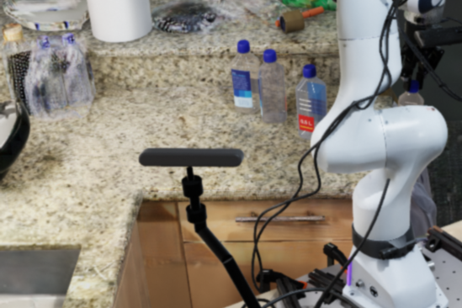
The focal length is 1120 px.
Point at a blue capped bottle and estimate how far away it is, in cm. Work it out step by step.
Position in the image: (278, 94)
Edge pixels: (259, 92), (285, 90)
Size in pixels = √((285 - 259)² + (92 - 90)²) = 26 px
Physical size ≈ 6.2 cm
Depth = focal length · physical size / size in pixels = 1120 · 6.2 / 26 = 267.1 cm
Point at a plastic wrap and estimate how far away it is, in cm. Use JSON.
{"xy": [208, 8], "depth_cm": 290.9}
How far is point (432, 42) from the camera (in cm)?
250.2
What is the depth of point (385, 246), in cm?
215.4
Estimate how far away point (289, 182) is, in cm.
251.3
